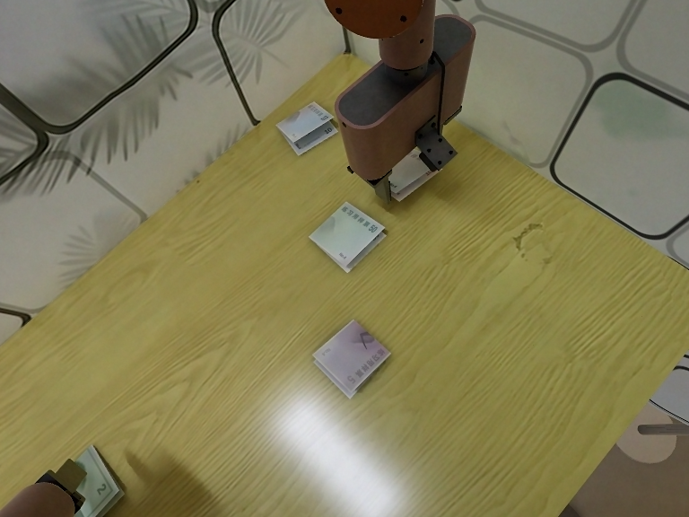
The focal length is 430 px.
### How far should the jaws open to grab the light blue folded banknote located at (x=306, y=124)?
Around 7.1 centimetres across.

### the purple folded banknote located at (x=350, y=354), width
Probably around 6.7 centimetres.

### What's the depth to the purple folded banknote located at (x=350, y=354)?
Looks like 46.9 centimetres.

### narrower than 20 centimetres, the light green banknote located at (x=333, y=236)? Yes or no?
Yes.

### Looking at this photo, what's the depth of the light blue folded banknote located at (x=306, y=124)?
Maybe 59.3 centimetres.

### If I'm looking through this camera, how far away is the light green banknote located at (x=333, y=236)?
Maybe 53.3 centimetres.

